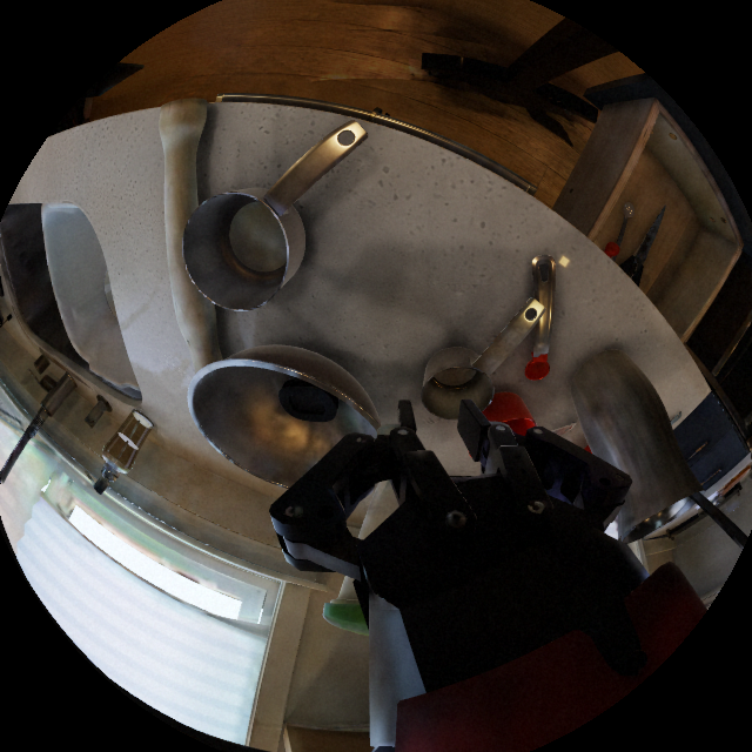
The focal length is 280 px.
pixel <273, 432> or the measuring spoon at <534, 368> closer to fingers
the measuring spoon at <534, 368>
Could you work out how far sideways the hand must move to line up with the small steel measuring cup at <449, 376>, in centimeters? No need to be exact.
right by 3 cm
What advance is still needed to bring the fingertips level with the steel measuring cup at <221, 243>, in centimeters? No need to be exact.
6 cm
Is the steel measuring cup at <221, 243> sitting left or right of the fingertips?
left
